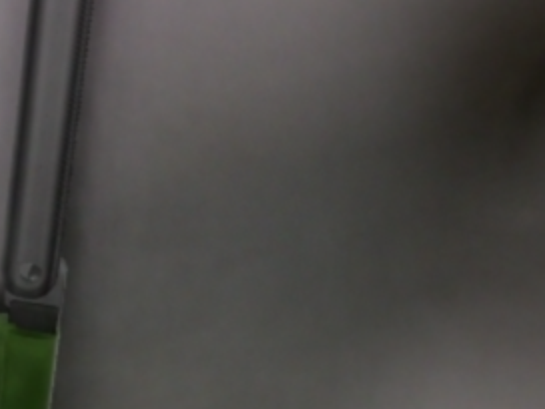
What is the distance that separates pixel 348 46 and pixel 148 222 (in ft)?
0.175

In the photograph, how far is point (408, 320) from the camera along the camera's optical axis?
0.692 feet

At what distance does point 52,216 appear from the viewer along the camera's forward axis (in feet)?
0.555

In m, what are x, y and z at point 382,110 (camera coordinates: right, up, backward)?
(0.021, 0.019, -0.197)

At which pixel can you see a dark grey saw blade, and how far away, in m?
(36, 184), 0.168 m

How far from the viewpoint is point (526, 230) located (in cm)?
21.0

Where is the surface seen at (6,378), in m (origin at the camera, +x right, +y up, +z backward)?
(-0.050, -0.033, -0.174)

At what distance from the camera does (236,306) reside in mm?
203

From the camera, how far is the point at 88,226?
7.58 inches

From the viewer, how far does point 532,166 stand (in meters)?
0.206

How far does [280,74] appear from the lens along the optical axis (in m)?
0.191

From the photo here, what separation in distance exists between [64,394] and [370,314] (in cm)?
6.8

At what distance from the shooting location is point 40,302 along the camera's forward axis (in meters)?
0.174

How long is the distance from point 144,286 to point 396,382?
6.0 centimetres
